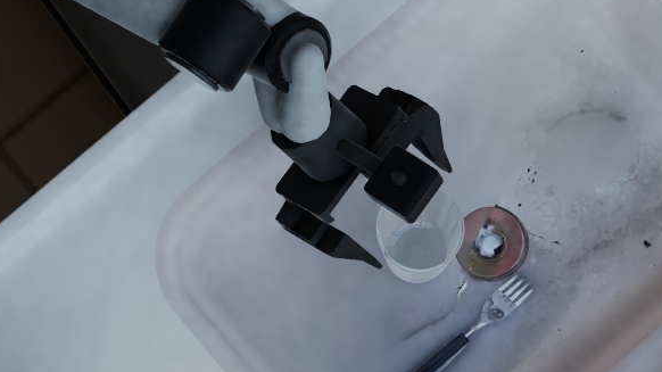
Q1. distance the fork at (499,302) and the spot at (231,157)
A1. Approximately 0.8 ft.

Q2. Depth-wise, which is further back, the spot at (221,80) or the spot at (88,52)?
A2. The spot at (88,52).

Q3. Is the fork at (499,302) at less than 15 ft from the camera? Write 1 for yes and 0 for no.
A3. 1

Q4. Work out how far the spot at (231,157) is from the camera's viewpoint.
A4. Approximately 6.5 ft.

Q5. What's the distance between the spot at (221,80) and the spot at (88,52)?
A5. Approximately 3.4 ft.

